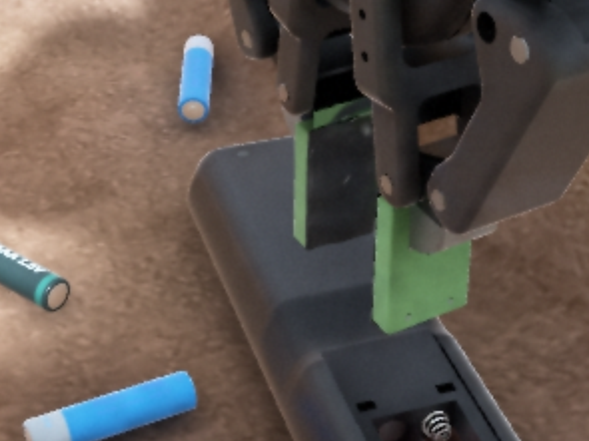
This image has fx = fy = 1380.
Which is at a greater distance from the camera, point (198, 194) or the blue battery seen at (136, 400)? Reply in plain English. Point (198, 194) is deeper.
Which is at a greater distance from the camera, point (406, 340) or point (116, 6)? Reply in plain English. Point (116, 6) is deeper.
does point (566, 260) sit further than 66 centimetres away from the lens
(Y/N) N
Depth to point (452, 120), please. Reply in plain English. I'd say 43 centimetres.
What's the distance to point (192, 192) from the camera position? Reply in plain English. The depth is 42 centimetres.
Estimate the distance from the camera to point (514, 354). Reply in plain English. I'd estimate 38 centimetres.
